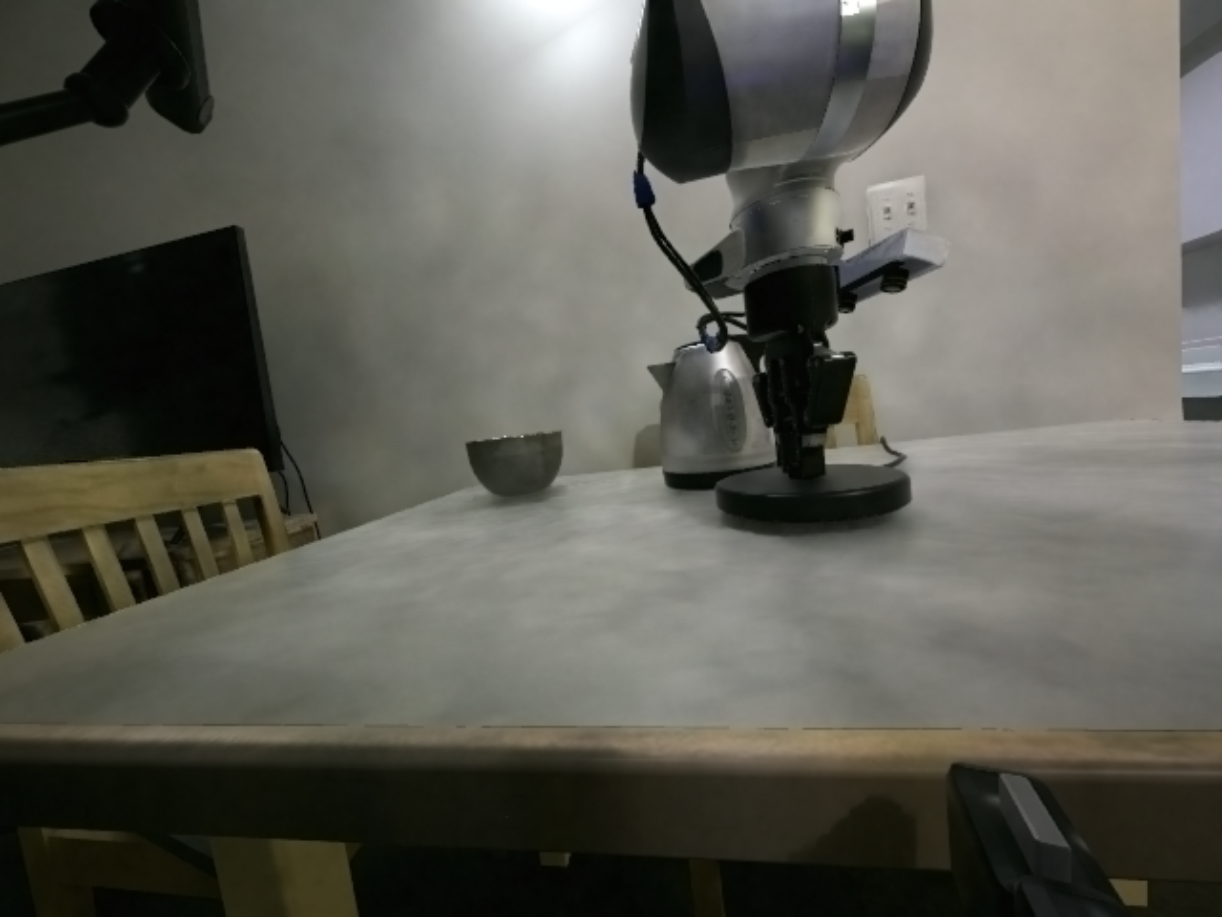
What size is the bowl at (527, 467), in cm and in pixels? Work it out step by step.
Actual size ≈ 13.8 cm
Edges: (473, 471), (561, 460)
Size in pixels = √((561 − 473)² + (471 − 460)²) = 89 px
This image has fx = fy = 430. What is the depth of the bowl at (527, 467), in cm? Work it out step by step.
Depth = focal length × actual size / size in pixels = 430 × 13.8 / 89 = 66.7 cm
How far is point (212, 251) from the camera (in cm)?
95.7
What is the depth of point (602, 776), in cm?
13.0
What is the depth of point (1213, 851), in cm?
10.6
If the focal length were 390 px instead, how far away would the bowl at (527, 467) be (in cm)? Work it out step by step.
Depth = focal length × actual size / size in pixels = 390 × 13.8 / 89 = 60.5 cm
